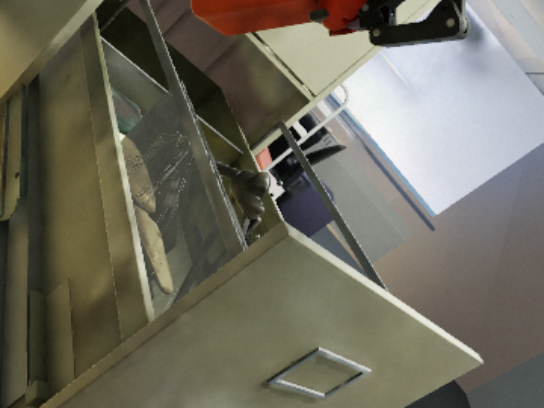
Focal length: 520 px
### How far into the scene is the spot at pixel (139, 290), counting from the camera?
1. 146.8cm
2. 294.5cm
3. 73.1cm
4. 36.4cm
4

### I want the one farther from the camera, the spot at pixel (209, 12) or the spot at pixel (67, 162).
1. the spot at pixel (209, 12)
2. the spot at pixel (67, 162)
2

### What is the depth value of the spot at pixel (27, 15)?
1. 36.4cm
2. 75.3cm
3. 17.6cm
2

### For my depth test, please say which of the spot at pixel (191, 381) and the spot at pixel (132, 2) is the farther object.
1. the spot at pixel (132, 2)
2. the spot at pixel (191, 381)
1

### Find the distance between the spot at pixel (352, 245) and the camera.
1. 145.1cm
2. 67.1cm
3. 31.1cm
4. 14.4cm
2

### Now find how far the spot at pixel (209, 12) is from the spot at pixel (352, 245).
1. 37.3cm
2. 21.4cm
1

### Please determine how far apart the spot at pixel (132, 2) and the spot at pixel (139, 290) are.
1. 62.4cm
2. 117.3cm
3. 33.2cm
2

